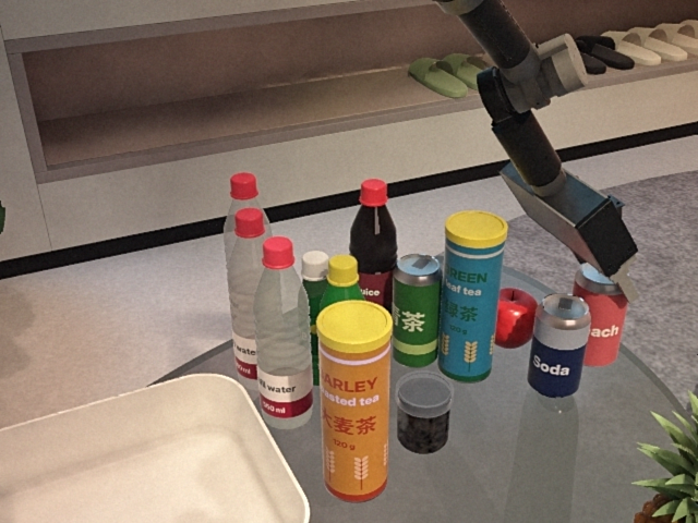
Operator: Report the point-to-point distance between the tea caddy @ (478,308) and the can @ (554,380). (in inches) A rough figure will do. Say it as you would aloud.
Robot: five inches
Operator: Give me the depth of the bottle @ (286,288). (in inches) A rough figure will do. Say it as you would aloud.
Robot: thirty-one inches
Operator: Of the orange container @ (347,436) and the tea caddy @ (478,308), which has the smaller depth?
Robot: the orange container
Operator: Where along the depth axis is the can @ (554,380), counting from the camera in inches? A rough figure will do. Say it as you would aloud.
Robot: thirty-six inches
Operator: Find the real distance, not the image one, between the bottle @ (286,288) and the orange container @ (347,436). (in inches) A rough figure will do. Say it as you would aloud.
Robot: six inches
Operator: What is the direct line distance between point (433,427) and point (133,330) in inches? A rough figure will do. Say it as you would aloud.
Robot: forty-one inches
